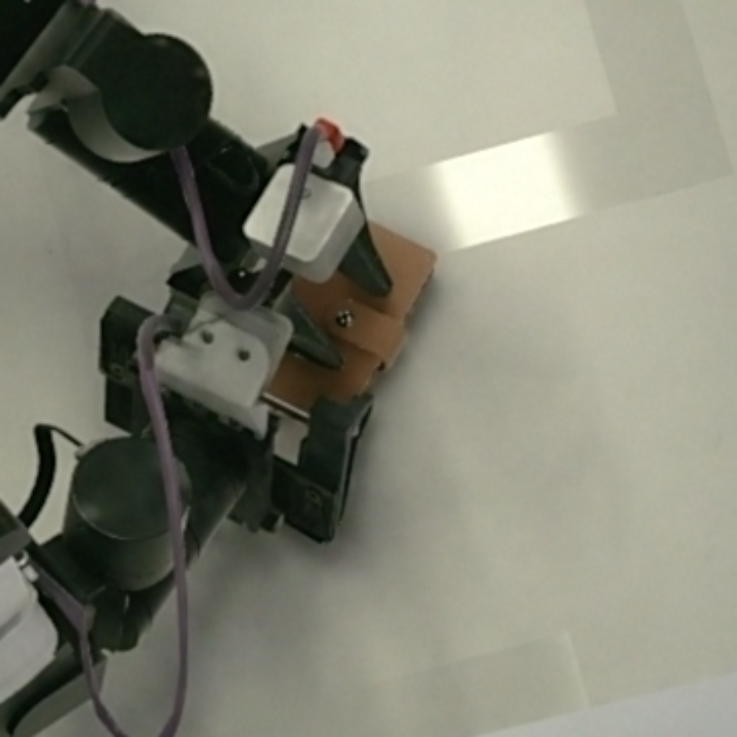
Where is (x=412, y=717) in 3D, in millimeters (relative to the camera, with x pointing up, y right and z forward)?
(-172, 22, 2813)

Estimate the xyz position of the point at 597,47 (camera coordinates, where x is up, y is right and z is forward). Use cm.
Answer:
(16.4, 11.7, 293.2)

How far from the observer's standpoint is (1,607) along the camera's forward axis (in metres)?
2.600

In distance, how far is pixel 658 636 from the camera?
110.88 inches

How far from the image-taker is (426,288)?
9.493 ft

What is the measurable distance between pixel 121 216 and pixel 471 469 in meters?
0.229

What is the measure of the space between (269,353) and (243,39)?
0.299 metres

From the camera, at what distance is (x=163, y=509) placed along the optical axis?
105.08 inches

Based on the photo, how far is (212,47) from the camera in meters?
2.952

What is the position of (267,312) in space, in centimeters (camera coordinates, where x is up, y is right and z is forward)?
(2.7, -4.8, 271.2)

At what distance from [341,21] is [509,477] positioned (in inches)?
10.50

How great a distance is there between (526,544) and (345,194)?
0.245 metres

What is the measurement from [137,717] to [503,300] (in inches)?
11.13

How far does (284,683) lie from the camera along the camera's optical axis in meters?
2.825

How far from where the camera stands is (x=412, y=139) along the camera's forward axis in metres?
2.923

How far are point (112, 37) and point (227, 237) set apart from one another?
0.444ft

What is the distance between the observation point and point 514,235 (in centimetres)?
290.0

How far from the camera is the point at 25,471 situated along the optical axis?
287.7 cm
